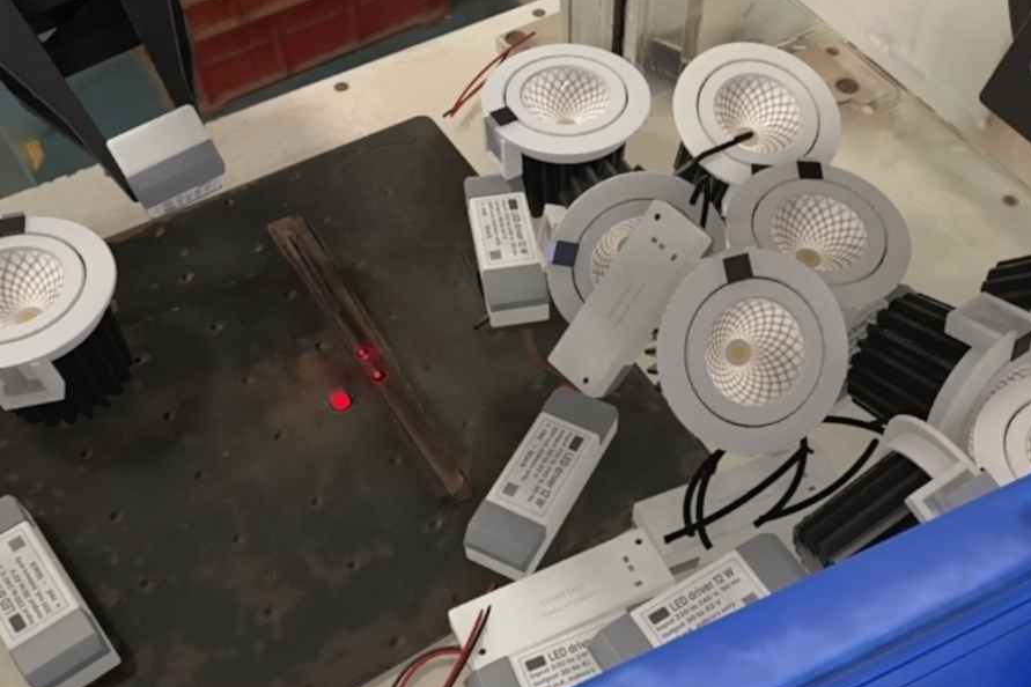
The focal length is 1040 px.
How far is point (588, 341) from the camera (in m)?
0.485
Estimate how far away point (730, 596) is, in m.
0.410
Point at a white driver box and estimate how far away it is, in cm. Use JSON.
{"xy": [154, 163], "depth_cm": 34.0}
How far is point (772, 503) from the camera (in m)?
0.458
